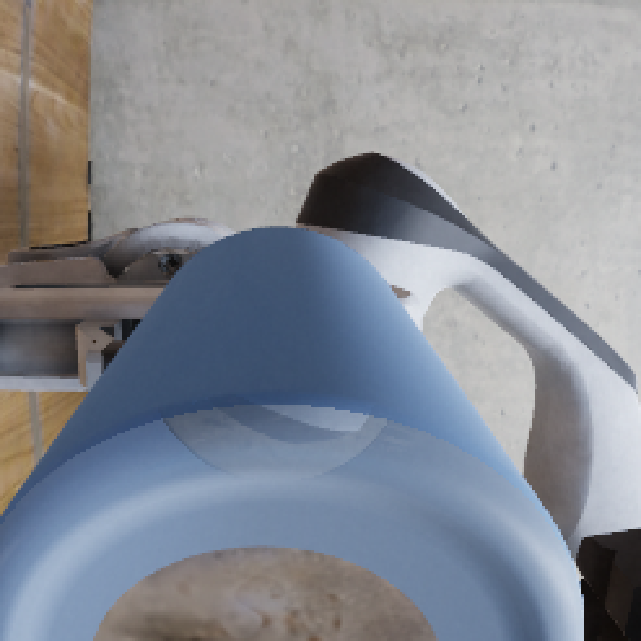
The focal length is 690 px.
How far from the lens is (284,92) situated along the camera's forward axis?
80.9 centimetres

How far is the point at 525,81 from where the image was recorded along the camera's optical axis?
0.825 meters

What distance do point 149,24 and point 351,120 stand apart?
0.931 feet

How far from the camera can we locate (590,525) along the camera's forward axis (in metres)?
0.413

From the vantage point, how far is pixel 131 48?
2.586 ft

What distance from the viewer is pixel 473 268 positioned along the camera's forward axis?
1.305ft

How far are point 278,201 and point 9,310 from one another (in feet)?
2.002

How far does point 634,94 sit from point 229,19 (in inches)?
21.68

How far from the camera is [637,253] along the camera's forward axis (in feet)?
2.841

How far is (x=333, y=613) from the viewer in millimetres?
65

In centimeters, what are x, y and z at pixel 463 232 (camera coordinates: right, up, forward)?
(8.2, 5.0, 38.8)

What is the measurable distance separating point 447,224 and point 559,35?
59.7 centimetres

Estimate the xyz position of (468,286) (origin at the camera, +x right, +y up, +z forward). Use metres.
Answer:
(0.089, 0.020, 0.406)

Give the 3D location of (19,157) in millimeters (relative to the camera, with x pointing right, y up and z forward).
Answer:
(-273, 146, 570)

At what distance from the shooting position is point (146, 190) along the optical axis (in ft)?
2.671

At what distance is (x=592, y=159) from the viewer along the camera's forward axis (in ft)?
2.772

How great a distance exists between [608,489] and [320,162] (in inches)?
21.51
